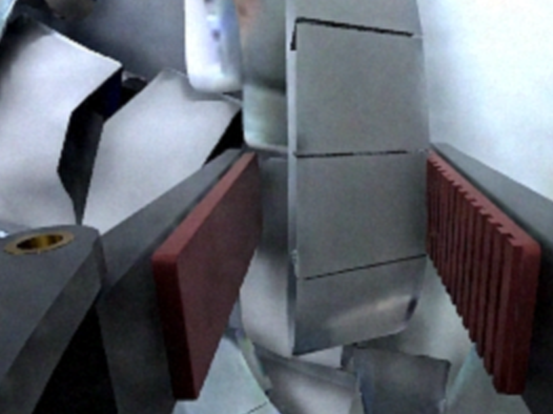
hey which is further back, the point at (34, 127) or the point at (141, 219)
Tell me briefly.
My answer is the point at (34, 127).
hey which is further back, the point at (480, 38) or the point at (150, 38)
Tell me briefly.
My answer is the point at (150, 38).
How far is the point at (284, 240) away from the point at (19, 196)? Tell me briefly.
Just about 69 mm.
